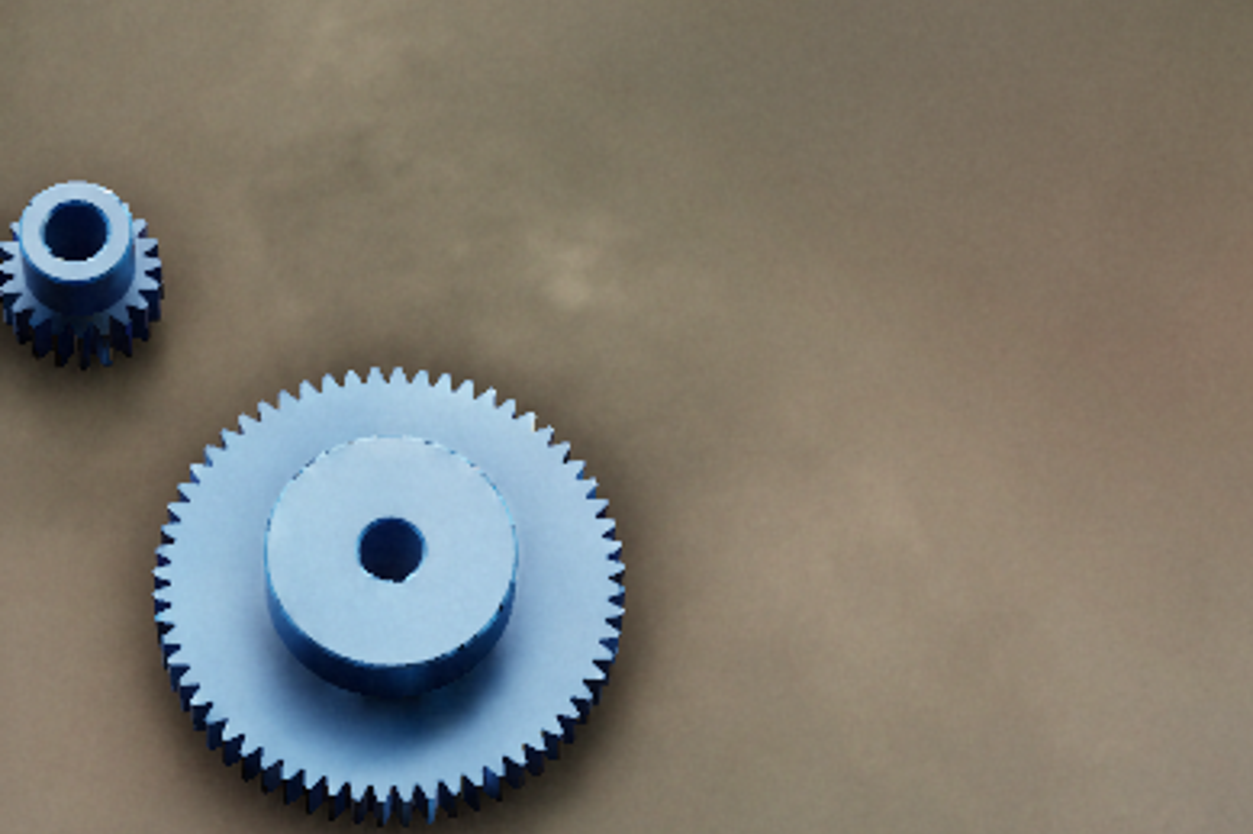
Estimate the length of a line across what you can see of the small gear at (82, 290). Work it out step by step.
Physical span ≈ 2.6 cm
Endpoints: (82, 183), (82, 369)
Span in pixels = 369 - 183 = 186 px
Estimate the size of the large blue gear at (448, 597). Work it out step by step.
Physical span ≈ 6.2 cm
Endpoints: (154, 597), (624, 597)
Span in pixels = 624 - 154 = 470 px
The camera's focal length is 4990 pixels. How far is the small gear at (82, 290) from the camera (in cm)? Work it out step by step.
Distance from the camera = focal length * physical span / span in pixels = 4990 * 2.6 / 186 = 69.8 cm
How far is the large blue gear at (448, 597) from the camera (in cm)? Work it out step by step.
Distance from the camera = focal length * physical span / span in pixels = 4990 * 6.2 / 470 = 65.8 cm
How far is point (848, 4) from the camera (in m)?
0.717
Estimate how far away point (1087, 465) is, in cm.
69.2
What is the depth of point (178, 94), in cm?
70.1
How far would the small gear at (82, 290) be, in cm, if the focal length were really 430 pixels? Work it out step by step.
Distance from the camera = focal length * physical span / span in pixels = 430 * 2.6 / 186 = 6.0 cm
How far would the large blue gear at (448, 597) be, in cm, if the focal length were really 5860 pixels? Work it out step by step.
Distance from the camera = focal length * physical span / span in pixels = 5860 * 6.2 / 470 = 77.3 cm
